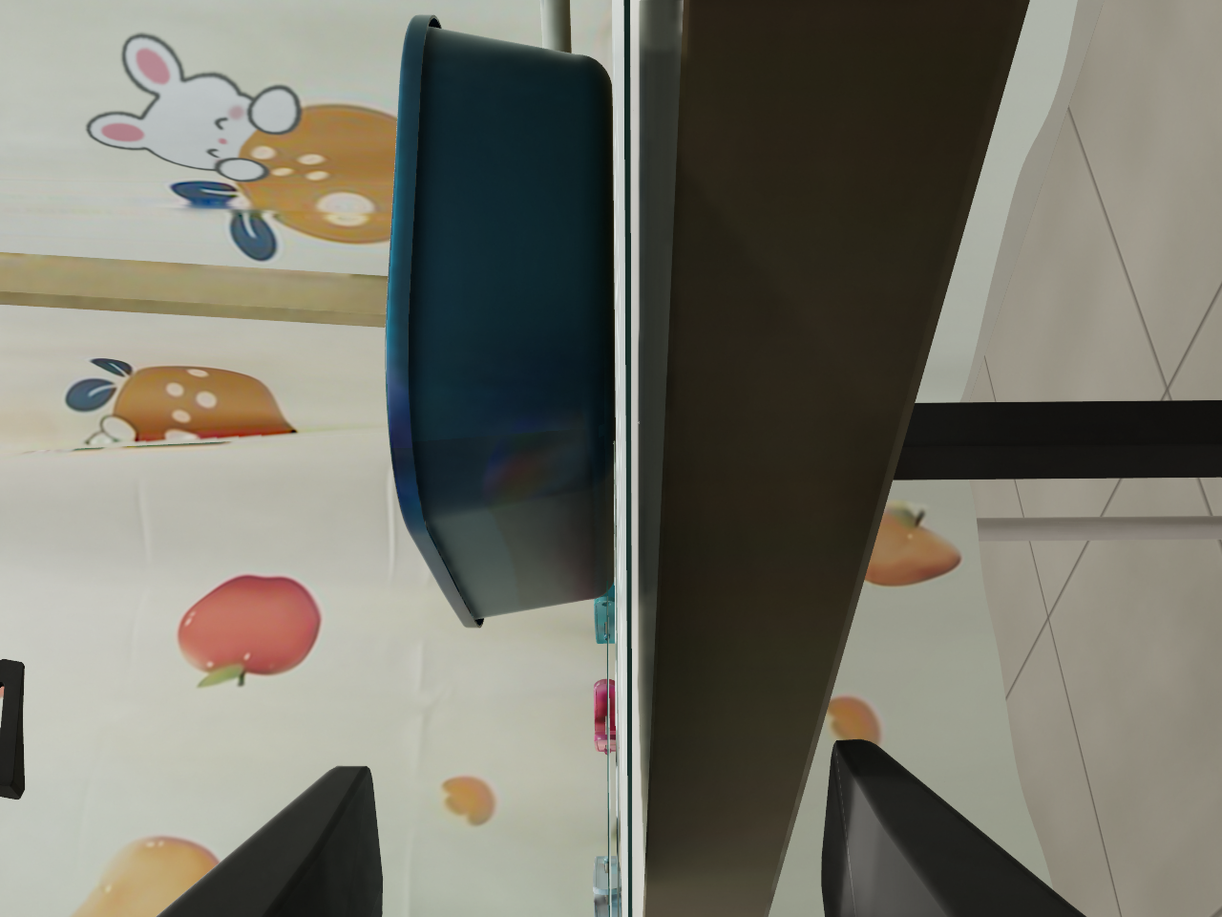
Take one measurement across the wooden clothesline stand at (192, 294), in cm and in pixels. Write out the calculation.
Actual size ≈ 2.9 cm
Edge pixels: (191, 315), (194, 263)
Size in pixels = √((194 − 191)² + (315 − 263)²) = 52 px
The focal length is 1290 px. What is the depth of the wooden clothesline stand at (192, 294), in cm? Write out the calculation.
Depth = focal length × actual size ÷ size in pixels = 1290 × 2.9 ÷ 52 = 71.9 cm
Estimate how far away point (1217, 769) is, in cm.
158.8
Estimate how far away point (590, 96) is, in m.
0.386
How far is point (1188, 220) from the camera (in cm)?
165.6
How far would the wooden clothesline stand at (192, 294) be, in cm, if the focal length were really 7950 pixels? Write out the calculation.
Depth = focal length × actual size ÷ size in pixels = 7950 × 2.9 ÷ 52 = 443.4 cm
